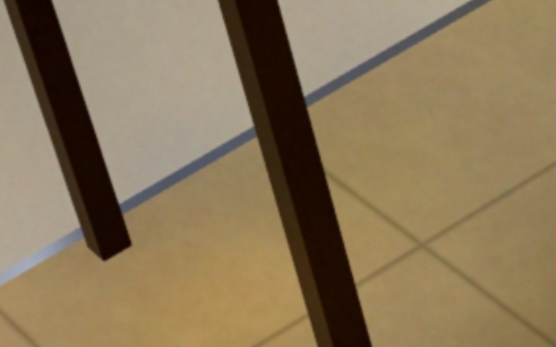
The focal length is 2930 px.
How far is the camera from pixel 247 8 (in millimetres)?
2580

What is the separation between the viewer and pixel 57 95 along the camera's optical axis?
3.218 m

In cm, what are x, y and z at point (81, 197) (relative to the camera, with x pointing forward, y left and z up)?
(330.0, 22.1, -2.8)

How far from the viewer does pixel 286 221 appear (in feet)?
9.017

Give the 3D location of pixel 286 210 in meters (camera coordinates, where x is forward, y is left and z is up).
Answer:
(2.733, -0.008, -0.035)

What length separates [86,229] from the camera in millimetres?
3349

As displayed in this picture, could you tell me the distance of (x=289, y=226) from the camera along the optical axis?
2748mm

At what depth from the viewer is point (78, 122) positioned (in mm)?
3249

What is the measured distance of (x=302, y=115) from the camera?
2.668 m

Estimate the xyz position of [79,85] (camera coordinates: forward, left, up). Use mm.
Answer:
(3229, 219, 97)

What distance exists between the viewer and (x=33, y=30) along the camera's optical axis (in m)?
3.164

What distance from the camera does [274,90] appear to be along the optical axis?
2.637 m
